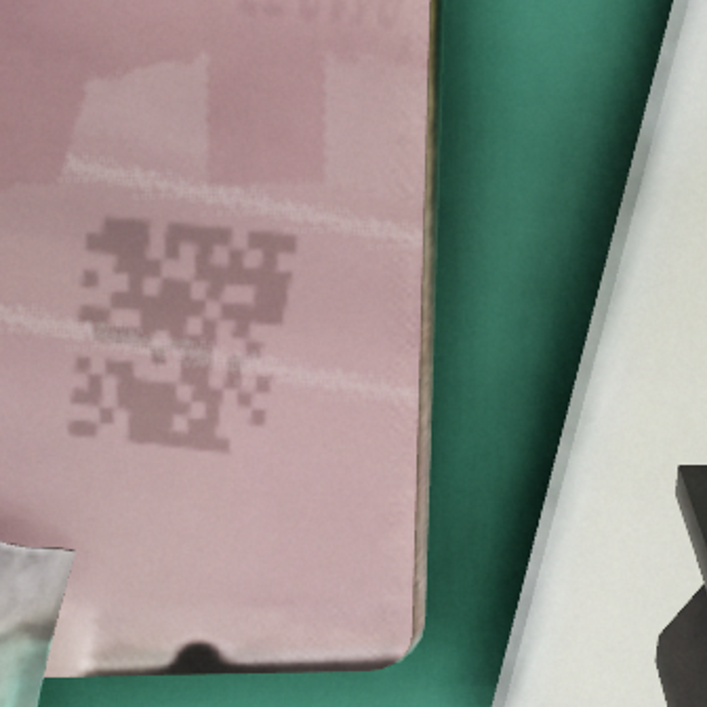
Input: Would you say point (472, 198) is behind point (695, 642), depth-wise, from the camera's view? Yes or no?
Output: yes
Input: Could you estimate how far point (114, 537) is from the camera?
Output: ~20.6 cm
Input: How far off is point (539, 160) from whoever took this picture?
Output: ~19.3 cm
Input: Compute the depth of point (695, 74) in camera coordinates.
Output: ~17.7 cm
Input: From the camera, how far is point (17, 375)?
Output: ~19.4 cm
Input: What's the camera depth reading for point (194, 617)?
Output: ~21.2 cm
Input: I want to know how far point (17, 375) is from point (695, 74).
Output: ~8.9 cm
